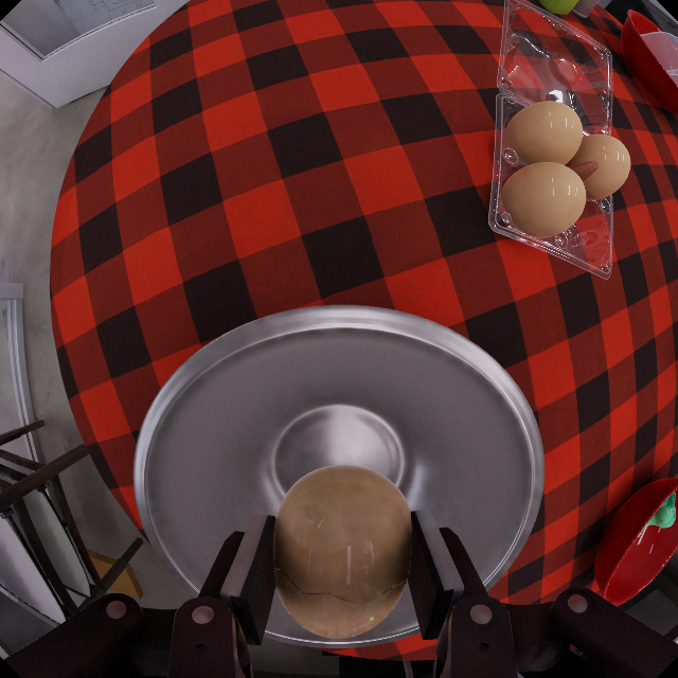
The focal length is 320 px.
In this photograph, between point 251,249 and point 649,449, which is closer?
point 251,249

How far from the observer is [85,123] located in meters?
0.837

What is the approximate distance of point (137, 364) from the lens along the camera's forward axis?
0.188 metres

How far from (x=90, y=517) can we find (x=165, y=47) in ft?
5.358

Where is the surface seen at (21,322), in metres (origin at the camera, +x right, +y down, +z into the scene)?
(-1.354, -0.070, 0.885)

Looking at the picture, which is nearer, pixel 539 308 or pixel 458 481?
pixel 458 481

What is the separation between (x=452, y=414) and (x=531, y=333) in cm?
8.9

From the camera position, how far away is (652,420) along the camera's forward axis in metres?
0.202

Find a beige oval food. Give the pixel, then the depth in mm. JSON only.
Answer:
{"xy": [304, 609], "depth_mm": 66}

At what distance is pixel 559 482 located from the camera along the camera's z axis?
20.3cm

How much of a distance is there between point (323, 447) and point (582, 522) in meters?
0.267

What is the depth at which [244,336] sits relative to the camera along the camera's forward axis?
0.113m

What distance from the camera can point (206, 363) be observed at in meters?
0.113

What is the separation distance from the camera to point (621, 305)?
0.193m

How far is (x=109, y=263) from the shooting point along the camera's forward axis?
0.598 ft

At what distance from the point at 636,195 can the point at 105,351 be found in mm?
468

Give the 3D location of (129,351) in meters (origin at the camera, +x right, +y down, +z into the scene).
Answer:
(-0.144, 0.008, 0.188)

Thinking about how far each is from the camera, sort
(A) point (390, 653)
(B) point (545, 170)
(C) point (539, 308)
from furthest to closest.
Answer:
(A) point (390, 653), (C) point (539, 308), (B) point (545, 170)

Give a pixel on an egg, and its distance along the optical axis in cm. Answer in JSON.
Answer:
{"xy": [556, 123], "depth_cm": 12.0}
